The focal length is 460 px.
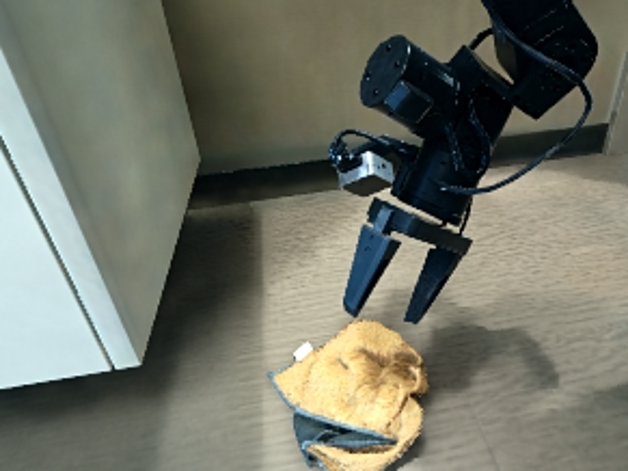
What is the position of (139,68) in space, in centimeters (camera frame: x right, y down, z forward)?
(-15.6, -15.3, 43.3)

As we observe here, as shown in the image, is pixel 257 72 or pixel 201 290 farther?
pixel 257 72

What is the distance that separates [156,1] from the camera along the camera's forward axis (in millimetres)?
530

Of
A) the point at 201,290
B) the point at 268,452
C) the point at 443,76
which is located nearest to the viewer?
the point at 443,76

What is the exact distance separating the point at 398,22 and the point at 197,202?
1.331 ft

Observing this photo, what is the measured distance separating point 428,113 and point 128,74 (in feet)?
0.834

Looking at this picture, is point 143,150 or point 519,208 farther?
point 519,208

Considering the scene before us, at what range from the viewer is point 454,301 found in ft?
1.706

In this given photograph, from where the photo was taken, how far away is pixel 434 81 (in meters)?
0.317

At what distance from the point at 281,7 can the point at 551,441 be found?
0.577m

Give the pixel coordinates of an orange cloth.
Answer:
(359,387)

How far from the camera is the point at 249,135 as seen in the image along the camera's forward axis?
0.695m

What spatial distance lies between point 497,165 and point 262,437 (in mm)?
587

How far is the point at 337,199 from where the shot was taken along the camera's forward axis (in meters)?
0.736

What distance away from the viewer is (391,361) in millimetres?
422

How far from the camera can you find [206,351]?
507 mm

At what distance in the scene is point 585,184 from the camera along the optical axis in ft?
2.281

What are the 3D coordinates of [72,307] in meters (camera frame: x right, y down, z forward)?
(-0.155, 0.046, 0.325)
